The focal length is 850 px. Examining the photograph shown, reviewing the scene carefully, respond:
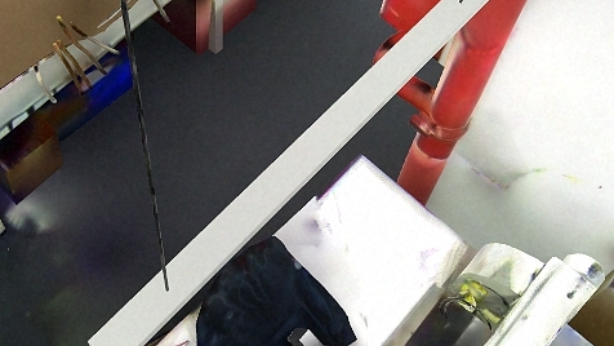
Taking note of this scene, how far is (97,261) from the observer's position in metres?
3.72

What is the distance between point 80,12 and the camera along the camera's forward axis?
10.380 ft

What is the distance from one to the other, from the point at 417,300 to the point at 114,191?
1727 millimetres

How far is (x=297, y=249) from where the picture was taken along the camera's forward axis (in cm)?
277.2

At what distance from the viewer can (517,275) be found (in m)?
2.52

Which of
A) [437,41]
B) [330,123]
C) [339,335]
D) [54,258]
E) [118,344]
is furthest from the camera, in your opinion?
[54,258]

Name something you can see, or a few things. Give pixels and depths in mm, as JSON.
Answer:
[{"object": "white sewing machine", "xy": [542, 297], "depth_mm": 2442}]

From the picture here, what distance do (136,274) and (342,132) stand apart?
2.25 meters

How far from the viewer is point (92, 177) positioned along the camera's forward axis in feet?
12.81

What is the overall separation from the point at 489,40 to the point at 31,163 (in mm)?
2131

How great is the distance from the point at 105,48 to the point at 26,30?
1.045ft

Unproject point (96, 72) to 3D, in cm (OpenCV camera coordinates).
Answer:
(-95.0, -45.0, 378.4)

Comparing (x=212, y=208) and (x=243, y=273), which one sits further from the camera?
(x=212, y=208)

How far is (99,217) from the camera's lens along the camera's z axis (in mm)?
3816

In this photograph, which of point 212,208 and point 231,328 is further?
point 212,208

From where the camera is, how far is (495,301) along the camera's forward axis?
2611 mm

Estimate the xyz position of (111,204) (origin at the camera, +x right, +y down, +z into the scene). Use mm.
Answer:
(-897, 145, 3851)

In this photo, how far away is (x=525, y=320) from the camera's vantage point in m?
2.40
